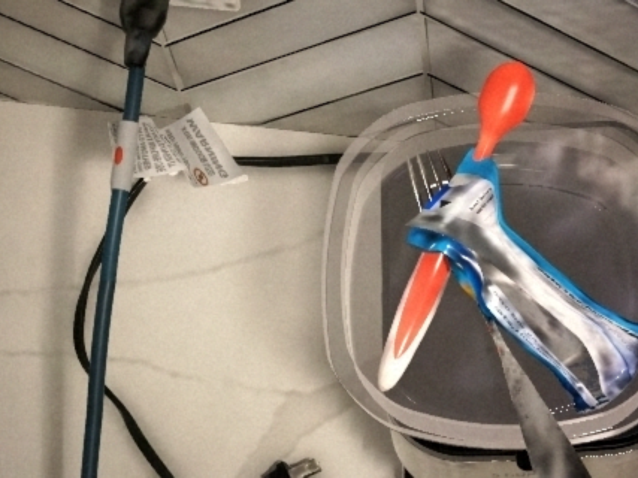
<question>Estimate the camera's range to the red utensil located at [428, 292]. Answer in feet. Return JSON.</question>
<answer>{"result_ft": 3.7}</answer>
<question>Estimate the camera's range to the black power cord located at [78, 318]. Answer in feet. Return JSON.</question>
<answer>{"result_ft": 4.7}</answer>
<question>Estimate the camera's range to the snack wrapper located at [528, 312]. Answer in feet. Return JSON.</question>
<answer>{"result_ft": 3.7}</answer>
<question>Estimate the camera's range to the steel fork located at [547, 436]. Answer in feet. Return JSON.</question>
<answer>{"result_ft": 3.4}</answer>
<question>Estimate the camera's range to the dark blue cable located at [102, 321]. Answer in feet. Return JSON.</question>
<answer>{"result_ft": 4.0}</answer>
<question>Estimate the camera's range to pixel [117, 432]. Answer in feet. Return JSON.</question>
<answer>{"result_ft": 4.6}</answer>
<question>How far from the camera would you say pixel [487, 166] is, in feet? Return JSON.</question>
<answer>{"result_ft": 3.7}</answer>
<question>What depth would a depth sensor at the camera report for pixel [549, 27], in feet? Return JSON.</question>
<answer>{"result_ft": 4.1}</answer>
